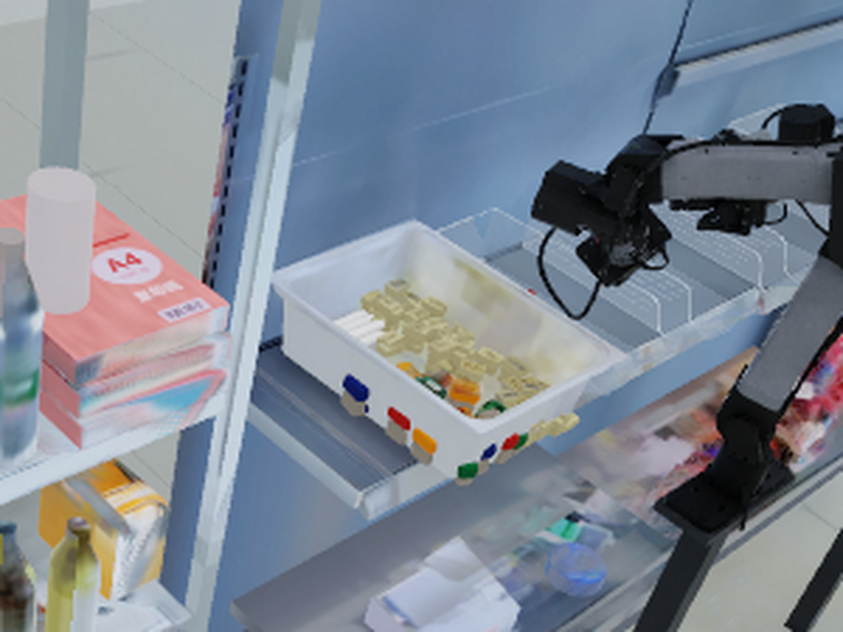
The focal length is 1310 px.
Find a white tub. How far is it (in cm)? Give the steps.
Location: (335, 349)
Opposite edges: (323, 255), (547, 423)
Size in the image = sqrt((547 - 323)^2 + (423 - 255)^2) = 280 px
Real size: about 35.8 cm
Depth = focal length * real size / size in the image = 1310 * 35.8 / 280 = 167.5 cm
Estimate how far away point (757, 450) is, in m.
1.547
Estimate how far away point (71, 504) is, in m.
1.724
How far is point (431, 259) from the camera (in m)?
1.765
